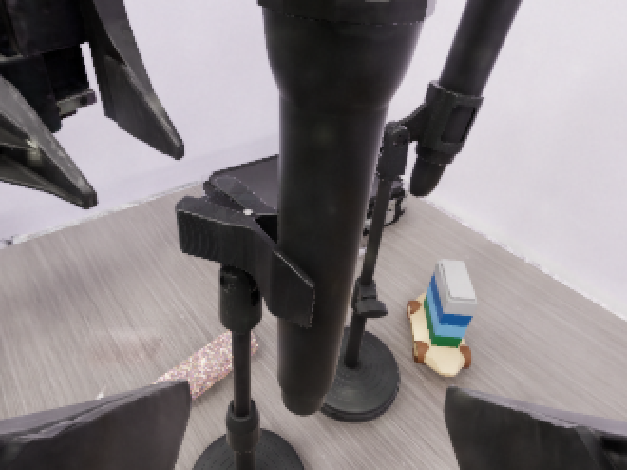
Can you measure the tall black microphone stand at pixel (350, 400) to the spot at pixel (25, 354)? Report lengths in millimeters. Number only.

372

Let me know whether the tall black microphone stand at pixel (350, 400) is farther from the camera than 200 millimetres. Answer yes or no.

yes

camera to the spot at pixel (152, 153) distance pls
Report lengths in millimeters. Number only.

774

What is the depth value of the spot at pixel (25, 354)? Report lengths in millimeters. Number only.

477

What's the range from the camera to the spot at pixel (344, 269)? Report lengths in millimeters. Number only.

159

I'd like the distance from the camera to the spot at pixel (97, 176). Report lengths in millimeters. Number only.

728

